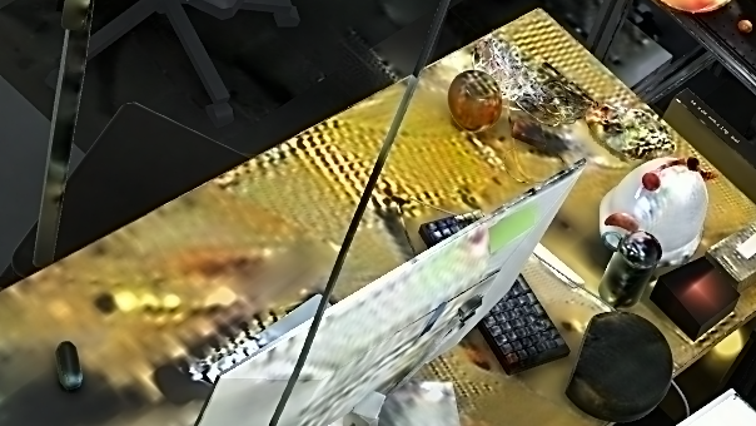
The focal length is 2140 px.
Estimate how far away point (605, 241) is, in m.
3.732
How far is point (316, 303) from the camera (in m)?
3.633
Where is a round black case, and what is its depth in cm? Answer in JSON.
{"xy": [627, 365], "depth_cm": 362.7}
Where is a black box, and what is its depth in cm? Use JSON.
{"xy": [694, 282], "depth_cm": 380.2}
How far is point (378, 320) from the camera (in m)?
3.124
